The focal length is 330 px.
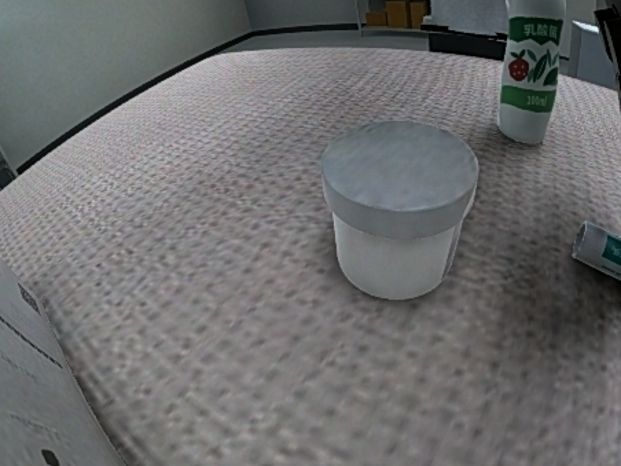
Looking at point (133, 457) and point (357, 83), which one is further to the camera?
point (357, 83)

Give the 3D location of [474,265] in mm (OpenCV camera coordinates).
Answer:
(66, 14, 120)

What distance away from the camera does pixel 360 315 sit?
4.48 inches

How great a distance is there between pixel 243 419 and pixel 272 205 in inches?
4.11

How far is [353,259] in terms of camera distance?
0.109 meters

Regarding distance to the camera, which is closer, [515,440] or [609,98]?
[515,440]

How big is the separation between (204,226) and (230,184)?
35mm

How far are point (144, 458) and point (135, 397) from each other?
2.4 cm

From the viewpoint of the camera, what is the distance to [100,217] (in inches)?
7.12

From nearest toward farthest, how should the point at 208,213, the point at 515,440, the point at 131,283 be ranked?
the point at 515,440
the point at 131,283
the point at 208,213

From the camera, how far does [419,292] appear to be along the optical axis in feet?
0.362

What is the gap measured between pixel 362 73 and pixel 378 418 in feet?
0.967

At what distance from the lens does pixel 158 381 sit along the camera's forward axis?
10.1 cm

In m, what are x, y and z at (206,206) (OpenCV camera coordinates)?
(-0.057, -0.014, 0.172)

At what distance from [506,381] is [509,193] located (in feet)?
0.317

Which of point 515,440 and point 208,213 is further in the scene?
point 208,213

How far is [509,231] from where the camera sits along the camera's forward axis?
0.423ft

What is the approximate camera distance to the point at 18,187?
25.3 cm

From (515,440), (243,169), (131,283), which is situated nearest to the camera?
(515,440)

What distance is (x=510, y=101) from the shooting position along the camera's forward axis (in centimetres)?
16.2

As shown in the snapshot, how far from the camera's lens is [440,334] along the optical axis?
103 mm

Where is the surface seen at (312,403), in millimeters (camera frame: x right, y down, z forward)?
(2, 53, 93)

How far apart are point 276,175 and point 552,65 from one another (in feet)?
0.582
